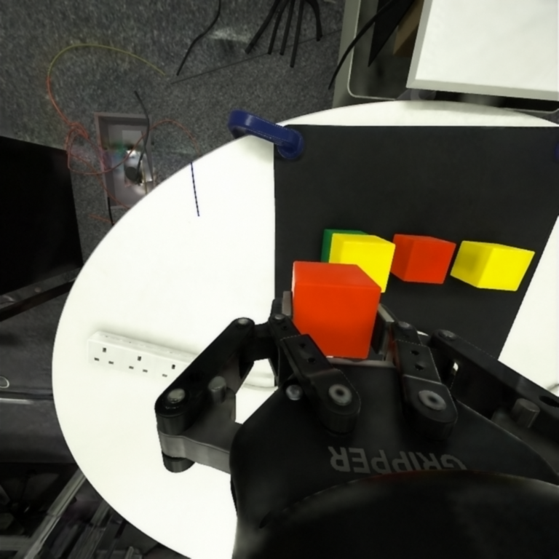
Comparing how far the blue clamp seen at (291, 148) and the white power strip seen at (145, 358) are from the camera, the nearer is the blue clamp.
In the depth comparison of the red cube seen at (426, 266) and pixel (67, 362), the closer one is the red cube seen at (426, 266).
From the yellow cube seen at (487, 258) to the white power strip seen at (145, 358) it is 48.9 centimetres.
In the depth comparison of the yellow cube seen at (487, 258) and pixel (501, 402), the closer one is pixel (501, 402).
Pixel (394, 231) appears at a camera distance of 30.3 centimetres.
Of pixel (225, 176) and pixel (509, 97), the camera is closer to pixel (225, 176).
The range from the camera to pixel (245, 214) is 30.0 centimetres.
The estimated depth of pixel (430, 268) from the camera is 26.8 centimetres.
